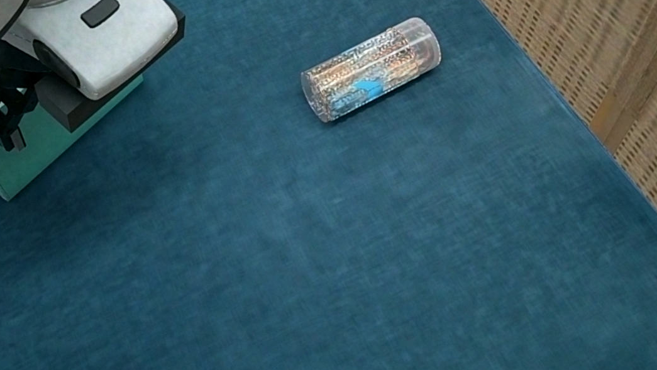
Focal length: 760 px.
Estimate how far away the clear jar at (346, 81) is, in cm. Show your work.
True size ≈ 10.0 cm
Edges: (308, 101), (411, 48)
Apparent size = √((411 − 308)² + (101 − 48)²) = 116 px
Distance from the camera = focal length × true size ÷ apparent size = 760 × 10.0 ÷ 116 = 65.5 cm
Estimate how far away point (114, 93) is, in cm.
43.8
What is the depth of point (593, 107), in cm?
130.0
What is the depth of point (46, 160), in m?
0.651
